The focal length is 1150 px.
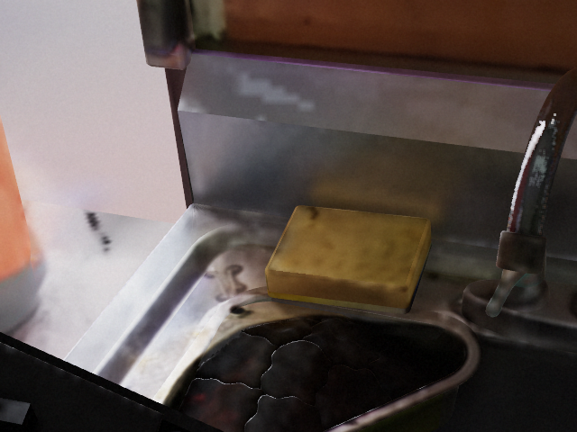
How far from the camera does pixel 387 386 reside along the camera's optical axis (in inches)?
28.35

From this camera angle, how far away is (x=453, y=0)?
74.7 cm

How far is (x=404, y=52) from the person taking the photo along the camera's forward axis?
78.0cm

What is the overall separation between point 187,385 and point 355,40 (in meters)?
0.261

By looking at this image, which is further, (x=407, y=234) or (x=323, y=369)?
(x=407, y=234)

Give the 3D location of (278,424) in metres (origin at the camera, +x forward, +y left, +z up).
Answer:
(0.690, 0.006, -0.125)

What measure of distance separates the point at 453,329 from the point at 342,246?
97 mm

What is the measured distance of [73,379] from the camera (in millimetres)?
481

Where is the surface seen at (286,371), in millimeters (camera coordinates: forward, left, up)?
(718, 1, -97)

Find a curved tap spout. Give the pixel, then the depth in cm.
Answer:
(538, 159), 53.3 cm

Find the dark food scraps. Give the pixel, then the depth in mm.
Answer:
(298, 359), 724 mm

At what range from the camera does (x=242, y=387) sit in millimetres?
714

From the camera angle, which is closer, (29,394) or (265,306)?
(29,394)

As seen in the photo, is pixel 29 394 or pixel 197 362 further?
pixel 197 362

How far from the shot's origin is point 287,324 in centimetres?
75.4

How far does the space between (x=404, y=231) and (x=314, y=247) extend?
0.205ft

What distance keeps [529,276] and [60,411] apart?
1.127ft

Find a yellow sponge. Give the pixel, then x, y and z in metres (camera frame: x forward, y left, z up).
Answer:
(354, 266), at (0.758, -0.044, -0.034)

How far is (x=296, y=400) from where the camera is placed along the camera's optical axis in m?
0.701

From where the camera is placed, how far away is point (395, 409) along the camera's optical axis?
678 mm

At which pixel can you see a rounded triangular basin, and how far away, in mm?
(424,403), 705 mm
